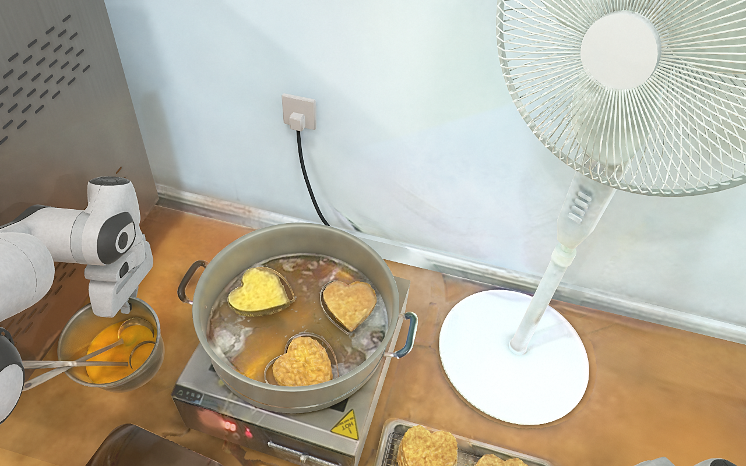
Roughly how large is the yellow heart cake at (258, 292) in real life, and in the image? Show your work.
True size ≈ 12.8 cm
Edges: (229, 304), (281, 283)
Apparent size = √((281 − 229)² + (304 − 283)²) = 56 px
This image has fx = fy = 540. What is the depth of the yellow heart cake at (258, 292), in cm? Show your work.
Depth = focal length × true size ÷ apparent size = 540 × 12.8 ÷ 56 = 123.4 cm
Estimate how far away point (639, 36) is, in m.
0.612
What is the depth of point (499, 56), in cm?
80.6
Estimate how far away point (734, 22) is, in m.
0.547
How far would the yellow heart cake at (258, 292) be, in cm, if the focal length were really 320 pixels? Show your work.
Depth = focal length × true size ÷ apparent size = 320 × 12.8 ÷ 56 = 73.1 cm
